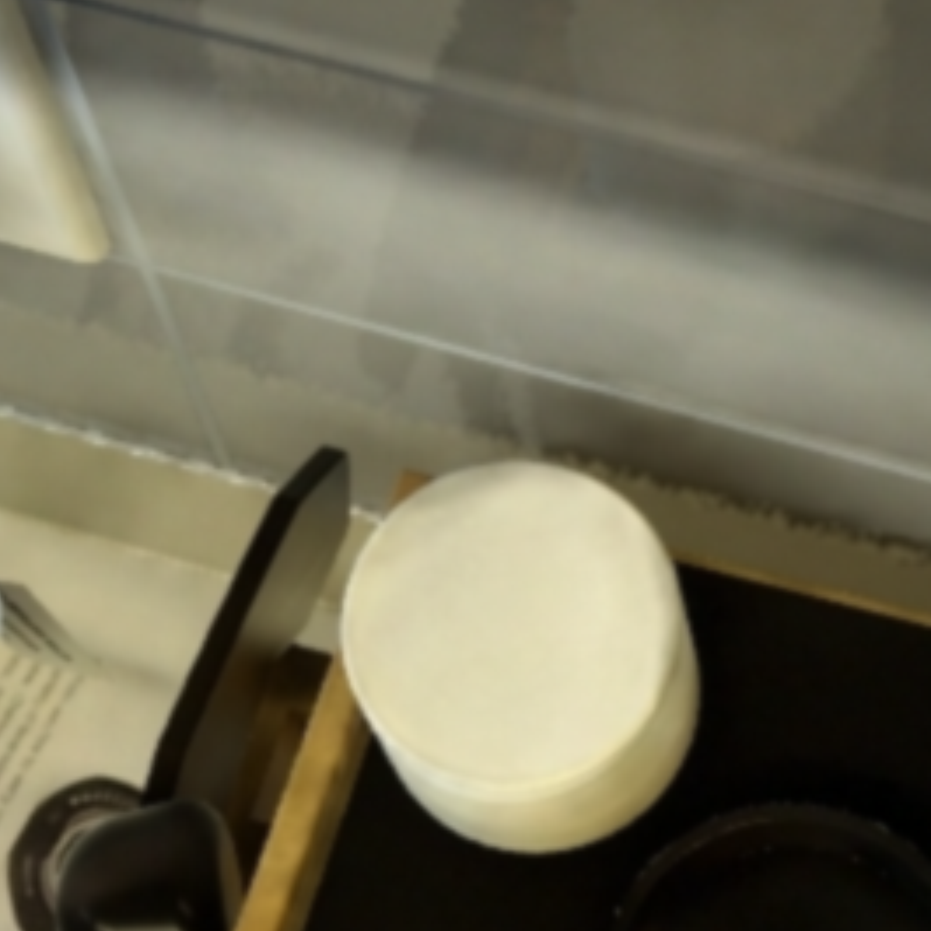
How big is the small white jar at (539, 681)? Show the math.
True size ~ 7.4 cm
Edges: (439, 479), (615, 832)
Apparent size = sqrt((615 - 439)**2 + (832 - 479)**2) = 394 px
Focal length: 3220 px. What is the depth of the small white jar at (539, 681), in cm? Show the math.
Depth = focal length * true size / apparent size = 3220 * 7.4 / 394 = 60.5 cm
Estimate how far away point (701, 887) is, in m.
0.600
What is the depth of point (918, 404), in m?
0.605
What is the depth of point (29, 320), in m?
0.713
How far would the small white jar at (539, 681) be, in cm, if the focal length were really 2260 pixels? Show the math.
Depth = focal length * true size / apparent size = 2260 * 7.4 / 394 = 42.4 cm
